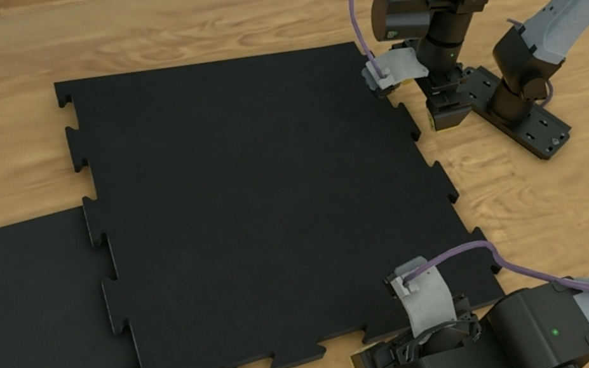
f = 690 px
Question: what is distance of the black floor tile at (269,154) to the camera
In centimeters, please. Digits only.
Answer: 96.4

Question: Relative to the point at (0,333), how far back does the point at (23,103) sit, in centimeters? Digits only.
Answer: 21.8

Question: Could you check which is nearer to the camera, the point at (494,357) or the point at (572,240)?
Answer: point at (494,357)

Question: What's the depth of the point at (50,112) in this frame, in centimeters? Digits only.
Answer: 99.2

